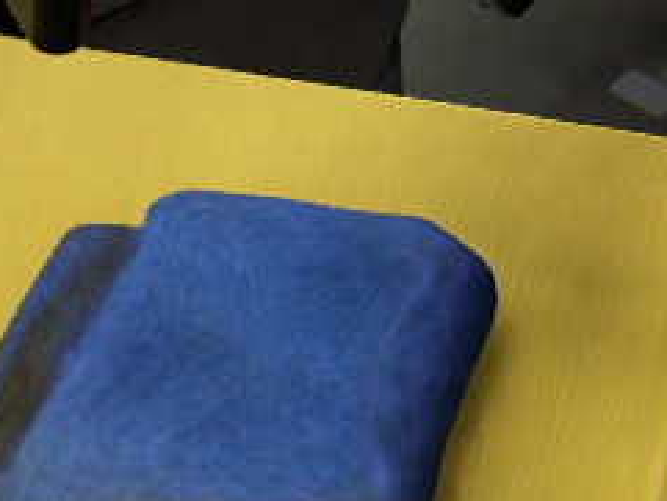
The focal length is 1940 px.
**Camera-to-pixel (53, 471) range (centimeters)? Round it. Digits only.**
73

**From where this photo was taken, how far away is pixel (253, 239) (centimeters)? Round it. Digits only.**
79

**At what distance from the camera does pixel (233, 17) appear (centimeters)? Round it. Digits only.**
148

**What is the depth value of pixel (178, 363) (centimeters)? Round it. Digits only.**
75

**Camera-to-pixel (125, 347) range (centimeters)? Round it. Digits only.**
75

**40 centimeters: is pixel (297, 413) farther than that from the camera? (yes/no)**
Yes

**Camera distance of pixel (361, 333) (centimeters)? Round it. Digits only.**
76

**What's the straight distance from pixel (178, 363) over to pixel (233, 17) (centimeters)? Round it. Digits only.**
77

